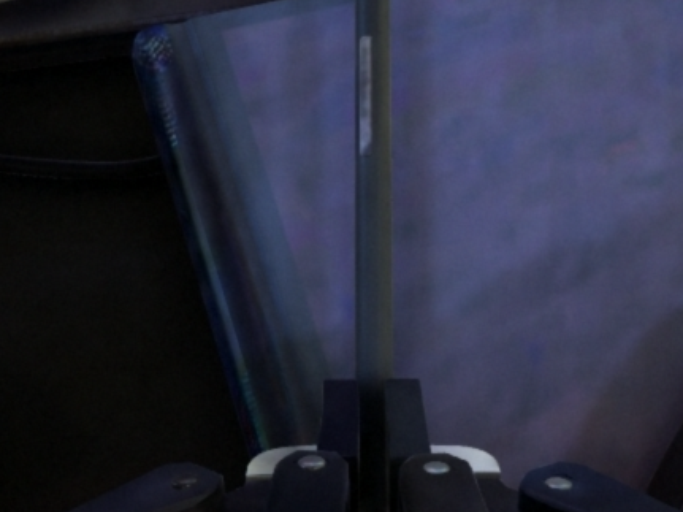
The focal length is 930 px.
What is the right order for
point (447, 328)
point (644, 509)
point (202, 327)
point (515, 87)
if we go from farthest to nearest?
1. point (202, 327)
2. point (515, 87)
3. point (447, 328)
4. point (644, 509)

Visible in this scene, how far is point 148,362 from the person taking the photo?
0.895 feet

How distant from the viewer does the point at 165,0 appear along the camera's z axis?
0.294 meters

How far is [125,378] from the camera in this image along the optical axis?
0.271 metres

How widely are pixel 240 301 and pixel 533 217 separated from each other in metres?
0.079

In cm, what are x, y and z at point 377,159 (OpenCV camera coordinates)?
(0.8, -2.1, 20.4)

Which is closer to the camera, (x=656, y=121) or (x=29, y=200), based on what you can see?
(x=656, y=121)

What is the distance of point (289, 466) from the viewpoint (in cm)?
14.7

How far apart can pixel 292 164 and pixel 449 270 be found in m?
0.049

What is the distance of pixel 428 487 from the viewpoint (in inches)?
5.55

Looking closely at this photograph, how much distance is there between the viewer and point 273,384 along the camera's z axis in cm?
22.3

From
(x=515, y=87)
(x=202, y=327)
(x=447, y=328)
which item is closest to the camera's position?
(x=447, y=328)

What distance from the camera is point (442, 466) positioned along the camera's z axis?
0.147 meters

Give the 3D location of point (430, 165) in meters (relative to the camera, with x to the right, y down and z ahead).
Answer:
(0.023, -0.024, 0.245)

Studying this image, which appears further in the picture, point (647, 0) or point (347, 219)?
point (647, 0)

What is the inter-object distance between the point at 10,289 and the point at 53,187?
1.32 inches

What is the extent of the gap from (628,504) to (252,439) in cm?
11.1

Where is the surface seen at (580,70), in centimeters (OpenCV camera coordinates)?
(6.7, -5.2, 26.1)

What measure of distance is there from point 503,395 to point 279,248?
6.6 centimetres

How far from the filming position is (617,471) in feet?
0.738

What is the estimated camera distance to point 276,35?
0.829 ft

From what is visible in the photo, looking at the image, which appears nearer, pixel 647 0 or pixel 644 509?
pixel 644 509

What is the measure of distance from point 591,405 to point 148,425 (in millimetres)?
123
